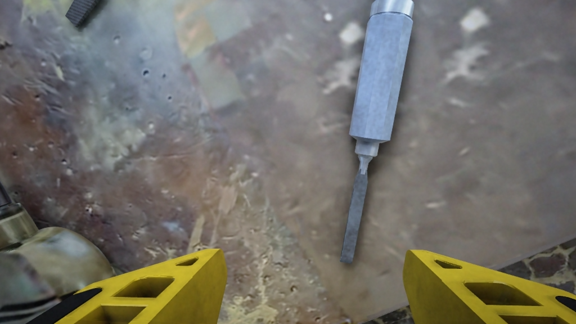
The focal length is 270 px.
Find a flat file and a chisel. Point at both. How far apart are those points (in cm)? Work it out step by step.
Flat file: at (78, 16), depth ≈ 22.9 cm
Chisel: at (370, 103), depth ≈ 19.2 cm
Gap across the image ≈ 24.9 cm
Depth gap = 22.9 − 19.2 = 3.7 cm
Distance = √(gap across the image² + depth gap²) = √(24.9² + 3.7²) = 25.2 cm
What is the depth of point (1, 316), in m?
0.209
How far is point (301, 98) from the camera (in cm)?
22.5
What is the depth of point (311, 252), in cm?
24.7
